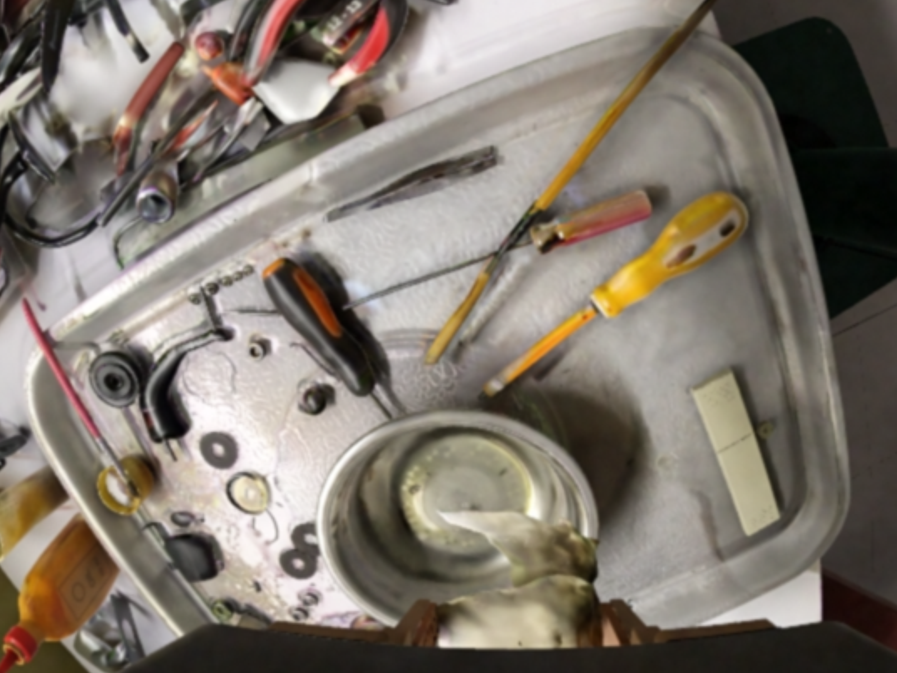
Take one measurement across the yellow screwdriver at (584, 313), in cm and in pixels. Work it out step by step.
True size ≈ 15.6 cm
Opposite edges: (483, 386), (741, 202)
Apparent size = sqrt((741 - 483)^2 + (386 - 202)^2) = 317 px
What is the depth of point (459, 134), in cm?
24.0
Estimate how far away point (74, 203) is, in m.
0.23
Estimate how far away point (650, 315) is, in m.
0.28
